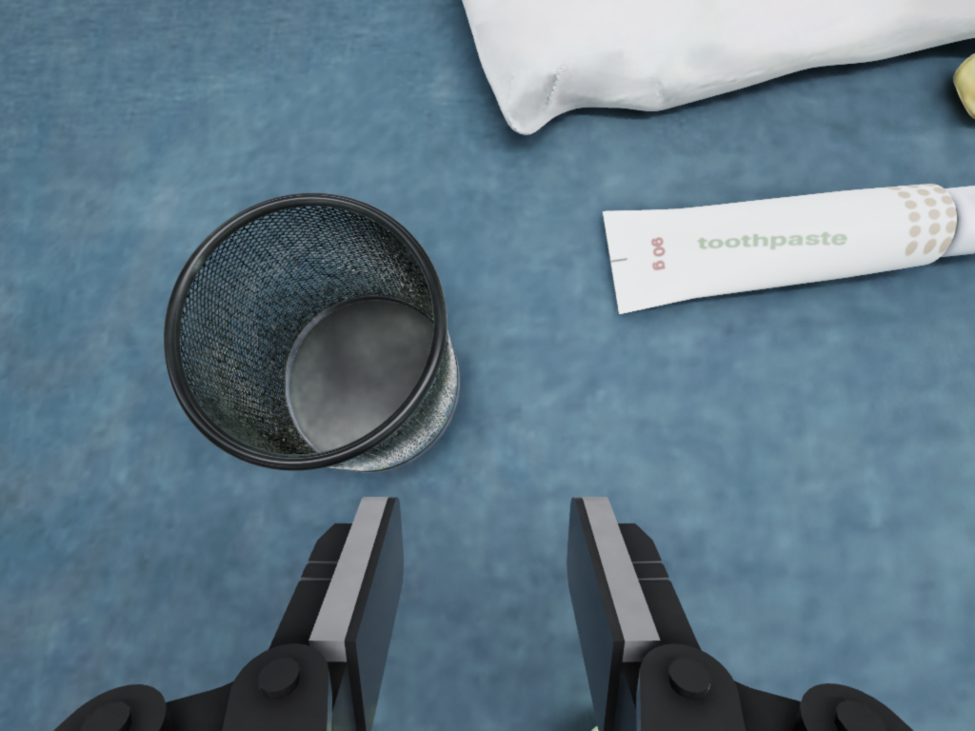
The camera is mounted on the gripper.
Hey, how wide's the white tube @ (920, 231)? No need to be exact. 4cm
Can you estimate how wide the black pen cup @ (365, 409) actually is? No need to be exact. 9cm
